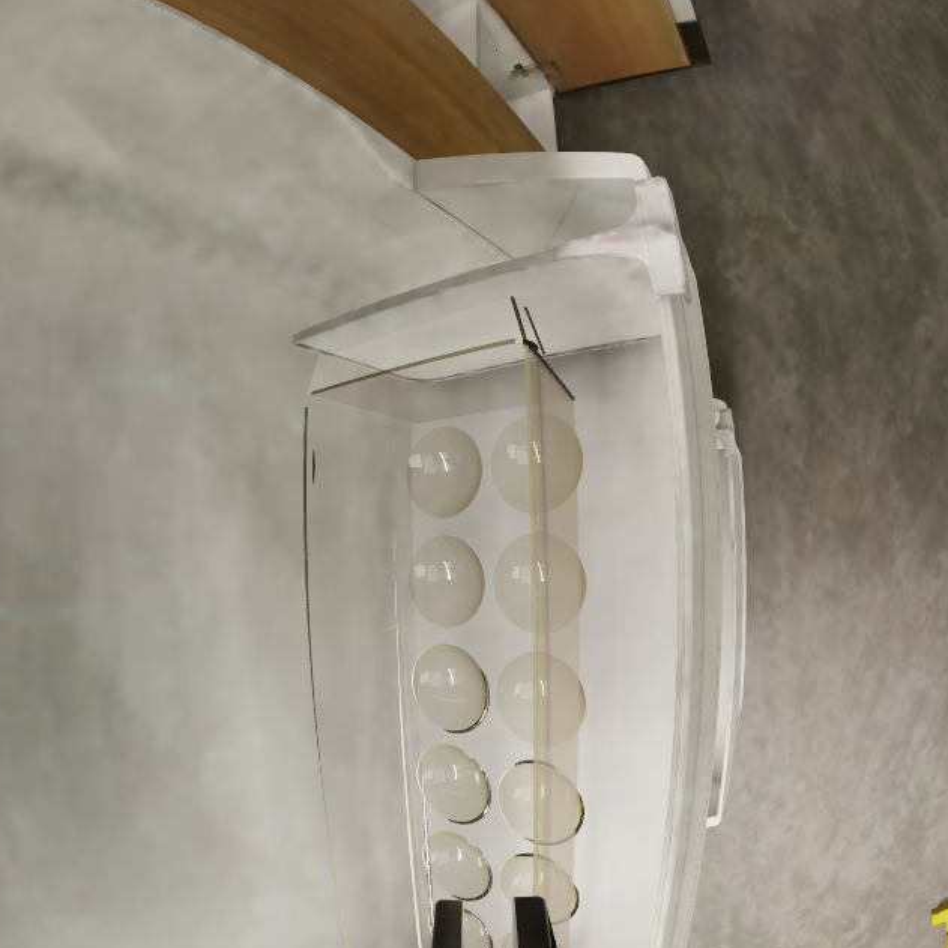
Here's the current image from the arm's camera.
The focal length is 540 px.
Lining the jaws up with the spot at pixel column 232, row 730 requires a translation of 0.106 metres left and 0.015 metres up.
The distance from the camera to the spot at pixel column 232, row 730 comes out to 0.201 metres.
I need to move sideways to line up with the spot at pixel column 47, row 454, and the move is 0.147 metres left.
